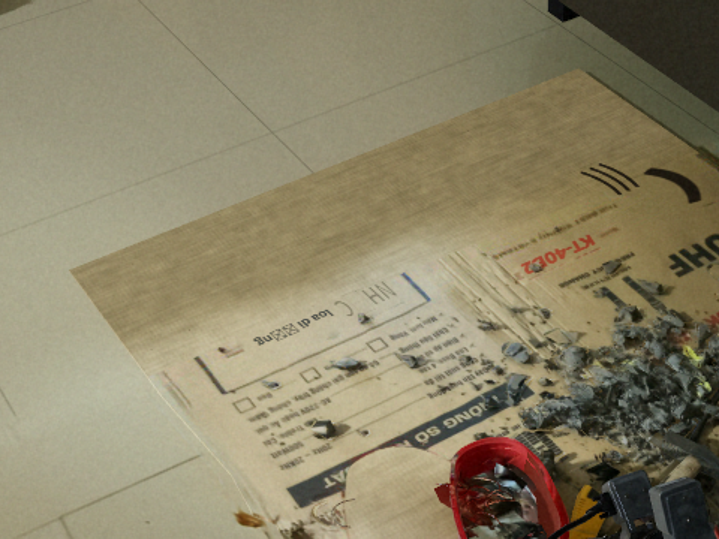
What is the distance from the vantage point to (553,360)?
1.979 m

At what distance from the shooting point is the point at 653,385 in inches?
75.40

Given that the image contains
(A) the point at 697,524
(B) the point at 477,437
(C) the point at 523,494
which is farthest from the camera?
(B) the point at 477,437

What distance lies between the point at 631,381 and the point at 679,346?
0.370 feet

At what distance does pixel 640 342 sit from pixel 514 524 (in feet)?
1.434

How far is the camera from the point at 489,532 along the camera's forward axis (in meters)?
1.677

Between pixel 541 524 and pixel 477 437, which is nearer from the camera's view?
pixel 541 524

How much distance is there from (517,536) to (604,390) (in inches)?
13.11

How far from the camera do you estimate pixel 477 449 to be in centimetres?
175.2

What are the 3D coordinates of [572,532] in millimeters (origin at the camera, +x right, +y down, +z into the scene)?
(263, 323, 1729)

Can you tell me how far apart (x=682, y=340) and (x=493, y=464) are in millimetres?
397

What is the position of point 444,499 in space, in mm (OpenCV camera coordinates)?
(103, 280, 1714)

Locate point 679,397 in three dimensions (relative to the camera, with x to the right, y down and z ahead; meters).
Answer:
(0.431, 0.173, 1.893)

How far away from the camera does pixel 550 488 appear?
1.695m

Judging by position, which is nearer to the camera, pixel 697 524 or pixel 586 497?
pixel 697 524

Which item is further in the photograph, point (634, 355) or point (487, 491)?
point (634, 355)

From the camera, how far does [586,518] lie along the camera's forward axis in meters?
1.322

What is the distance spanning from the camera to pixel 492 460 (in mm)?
1763

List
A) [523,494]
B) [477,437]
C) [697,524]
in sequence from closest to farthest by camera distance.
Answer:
[697,524] < [523,494] < [477,437]

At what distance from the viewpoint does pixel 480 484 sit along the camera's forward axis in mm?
1741

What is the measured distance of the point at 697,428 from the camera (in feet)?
6.086

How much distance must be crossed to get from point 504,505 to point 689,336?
0.466 m

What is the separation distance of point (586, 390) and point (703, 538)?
0.664m
